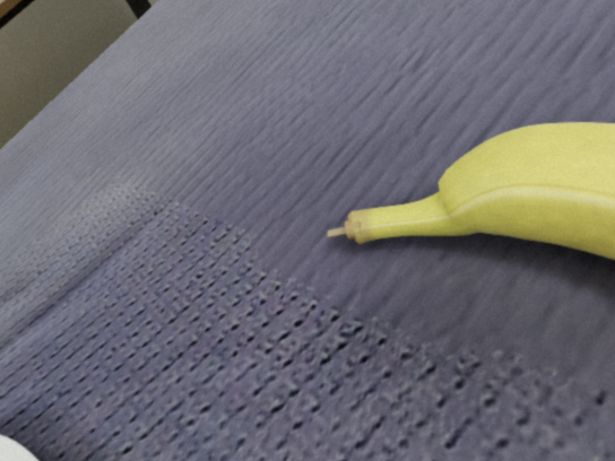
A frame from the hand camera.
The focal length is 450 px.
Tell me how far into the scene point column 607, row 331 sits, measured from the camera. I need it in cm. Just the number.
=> 15.5
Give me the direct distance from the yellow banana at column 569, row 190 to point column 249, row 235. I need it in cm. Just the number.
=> 14.5
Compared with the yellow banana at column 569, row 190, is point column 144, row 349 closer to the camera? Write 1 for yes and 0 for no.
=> 0
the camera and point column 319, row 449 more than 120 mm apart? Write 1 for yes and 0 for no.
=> 1
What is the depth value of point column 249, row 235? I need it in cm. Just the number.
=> 24.5
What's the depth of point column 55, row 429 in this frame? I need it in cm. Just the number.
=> 20.1
